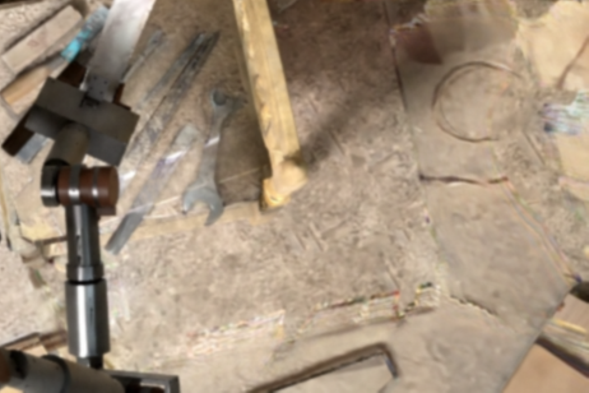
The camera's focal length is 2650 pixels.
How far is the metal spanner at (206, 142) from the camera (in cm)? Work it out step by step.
Real size ≈ 16.6 cm
Endpoints: (202, 198), (211, 89)
Apparent size = √((211 - 202)² + (198 - 89)²) = 109 px
Distance = focal length · real size / apparent size = 2650 · 16.6 / 109 = 403.6 cm
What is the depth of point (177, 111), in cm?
400.4
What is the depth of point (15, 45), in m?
3.976
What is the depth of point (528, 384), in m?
4.319
